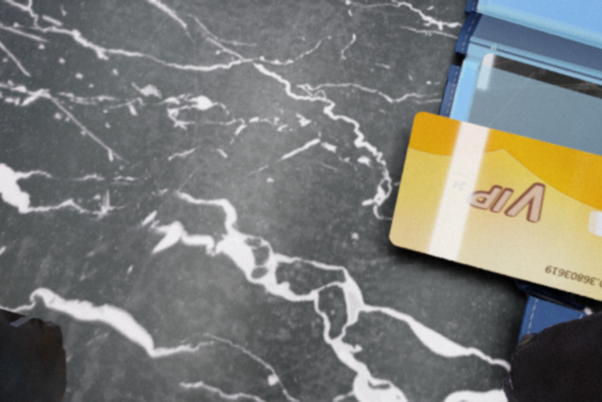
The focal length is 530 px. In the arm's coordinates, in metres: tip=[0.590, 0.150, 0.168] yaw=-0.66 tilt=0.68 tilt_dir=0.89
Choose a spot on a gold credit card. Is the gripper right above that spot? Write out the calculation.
Gold credit card: at (559, 235)
Going straight down, the gripper lands at: (265, 343)
Offset right in the picture ~ 0.107 m
Offset up in the picture ~ 0.037 m
Picture right, in the arm's axes = (cos(yaw), sin(yaw)) = (cos(-0.66), sin(-0.66)) = (0.790, -0.613)
Picture up, in the arm's axes = (-sin(yaw), cos(yaw)) = (0.613, 0.790)
Move = offset right * picture right + offset up * picture up = 0.107 * (0.790, -0.613) + 0.037 * (0.613, 0.790) = (0.107, -0.036) m
Goal = tip + move = (0.590, 0.150) + (0.107, -0.036) = (0.697, 0.114) m
Distance to move = sqrt(0.107**2 + (-0.036)**2) = 0.113 m
Lined up (within 0.02 m)? 0.113 >= 0.02, so no
